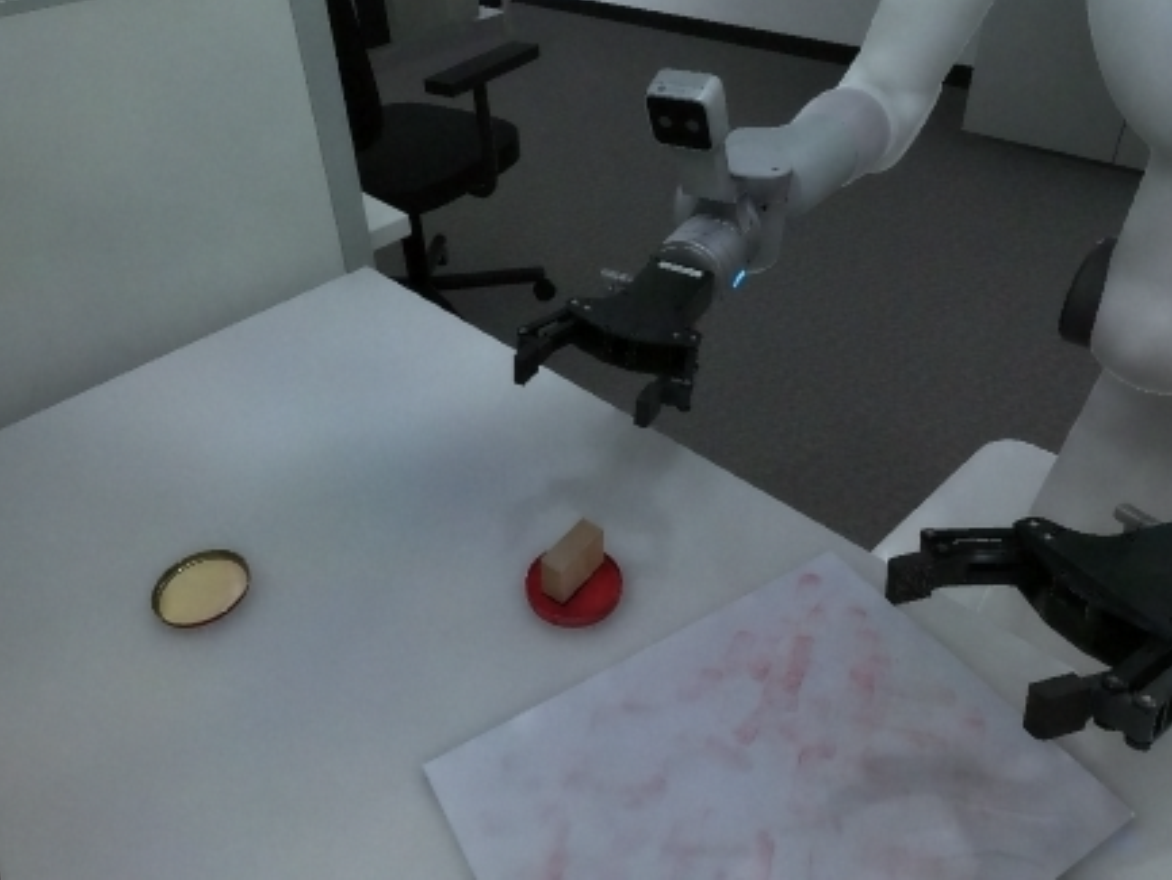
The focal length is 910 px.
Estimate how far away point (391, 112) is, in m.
2.189
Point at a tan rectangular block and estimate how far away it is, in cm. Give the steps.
Location: (561, 567)
Opposite edges: (541, 594), (603, 532)
Size in the image = sqrt((603 - 541)^2 + (594 - 532)^2) = 88 px
Actual size ≈ 5.6 cm
Distance = focal length * actual size / size in the image = 910 * 5.6 / 88 = 57.9 cm
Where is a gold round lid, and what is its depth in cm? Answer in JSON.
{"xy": [188, 597], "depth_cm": 62.2}
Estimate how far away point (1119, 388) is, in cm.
101.9
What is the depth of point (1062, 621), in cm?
35.1
